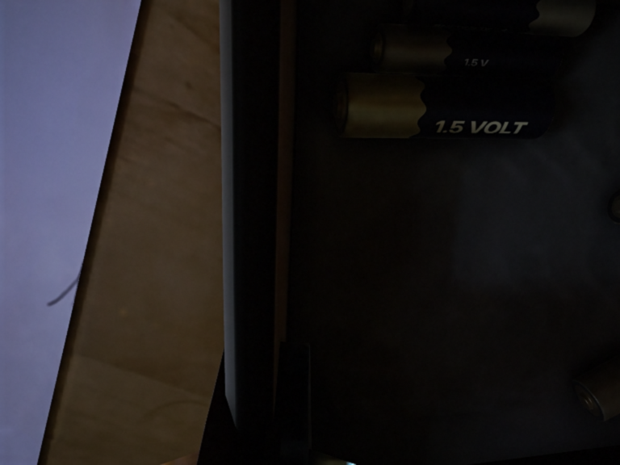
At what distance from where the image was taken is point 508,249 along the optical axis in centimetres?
13.6

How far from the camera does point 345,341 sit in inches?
5.30

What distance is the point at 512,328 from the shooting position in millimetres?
145

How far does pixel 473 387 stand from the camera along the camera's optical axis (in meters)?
0.149

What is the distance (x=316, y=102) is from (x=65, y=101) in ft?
0.219

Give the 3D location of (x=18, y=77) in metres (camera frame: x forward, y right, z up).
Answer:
(0.122, -0.074, 0.039)

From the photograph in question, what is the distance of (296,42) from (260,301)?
6.4 centimetres

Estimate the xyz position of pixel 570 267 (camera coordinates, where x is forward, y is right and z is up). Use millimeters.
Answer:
(142, 77, -10)

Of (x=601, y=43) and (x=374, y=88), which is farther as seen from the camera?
(x=601, y=43)

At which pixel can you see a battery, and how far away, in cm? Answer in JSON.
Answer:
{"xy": [476, 52], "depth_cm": 10.6}

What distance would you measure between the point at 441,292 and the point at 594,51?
73 millimetres

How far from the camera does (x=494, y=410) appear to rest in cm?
15.3

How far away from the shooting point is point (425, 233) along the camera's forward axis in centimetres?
12.9

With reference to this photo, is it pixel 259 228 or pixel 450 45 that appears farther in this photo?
pixel 450 45

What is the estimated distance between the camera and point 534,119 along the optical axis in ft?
0.360

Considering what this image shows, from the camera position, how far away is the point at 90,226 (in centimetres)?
13.7

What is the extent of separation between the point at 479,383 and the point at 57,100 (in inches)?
5.72

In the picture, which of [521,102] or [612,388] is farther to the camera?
[612,388]
